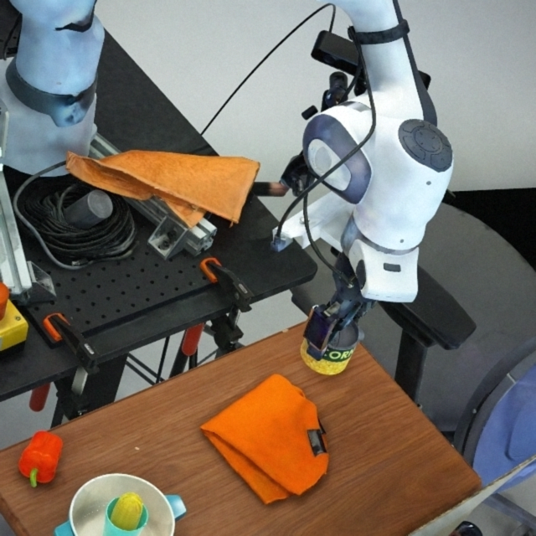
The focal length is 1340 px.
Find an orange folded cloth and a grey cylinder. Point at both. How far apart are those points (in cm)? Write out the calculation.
Orange folded cloth: pixel (251, 430), depth ≈ 175.7 cm
Grey cylinder: pixel (96, 201), depth ≈ 189.1 cm
Offset in the image plane ≈ 37.9 cm
Depth offset = 189.1 - 175.7 = 13.4 cm
Total distance = √(offset in the image plane² + depth offset²) = √(37.9² + 13.4²) = 40.2 cm
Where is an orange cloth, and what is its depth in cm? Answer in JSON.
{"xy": [146, 171], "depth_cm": 194.1}
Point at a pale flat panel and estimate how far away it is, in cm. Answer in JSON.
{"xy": [450, 517], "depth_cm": 167.2}
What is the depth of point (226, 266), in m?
1.989
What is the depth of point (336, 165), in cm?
146.1
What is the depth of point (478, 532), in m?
1.883
